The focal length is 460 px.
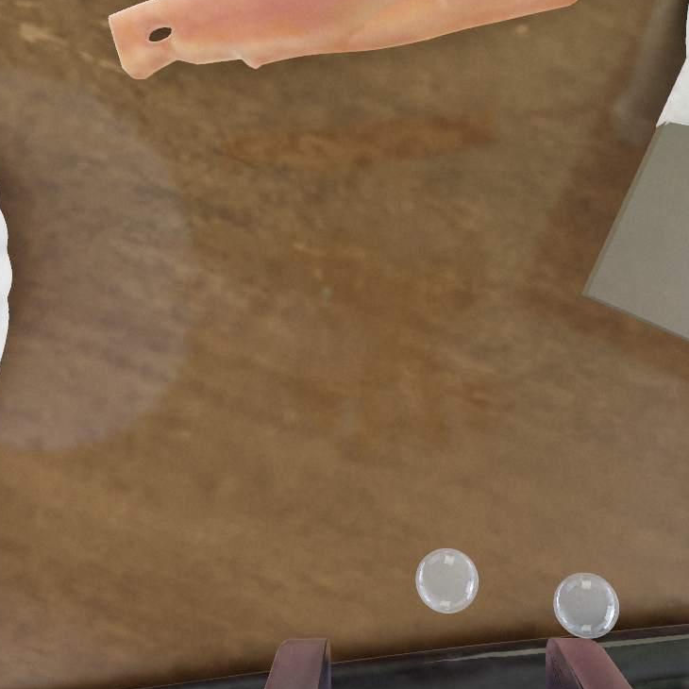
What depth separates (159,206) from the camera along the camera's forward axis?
145 millimetres

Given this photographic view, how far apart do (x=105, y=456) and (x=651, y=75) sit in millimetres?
204

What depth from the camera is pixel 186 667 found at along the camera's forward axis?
152 mm

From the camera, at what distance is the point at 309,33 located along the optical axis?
0.098 meters

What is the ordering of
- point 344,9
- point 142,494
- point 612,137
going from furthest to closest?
point 142,494
point 612,137
point 344,9

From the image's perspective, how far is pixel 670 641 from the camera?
130 mm

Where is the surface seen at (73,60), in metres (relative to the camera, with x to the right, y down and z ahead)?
(-0.082, -0.087, 0.145)

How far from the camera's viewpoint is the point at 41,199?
148 mm

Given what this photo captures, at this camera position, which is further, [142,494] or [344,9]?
[142,494]

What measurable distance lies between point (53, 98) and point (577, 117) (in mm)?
160

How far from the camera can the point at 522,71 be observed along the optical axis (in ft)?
0.432

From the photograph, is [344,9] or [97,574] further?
[97,574]

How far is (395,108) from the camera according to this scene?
0.136 meters

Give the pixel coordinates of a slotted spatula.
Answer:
(272, 3)

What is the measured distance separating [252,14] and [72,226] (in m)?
0.089

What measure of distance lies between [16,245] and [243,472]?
3.93 inches

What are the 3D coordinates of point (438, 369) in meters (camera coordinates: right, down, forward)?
(0.029, 0.007, 0.139)

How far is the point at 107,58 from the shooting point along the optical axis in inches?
5.66
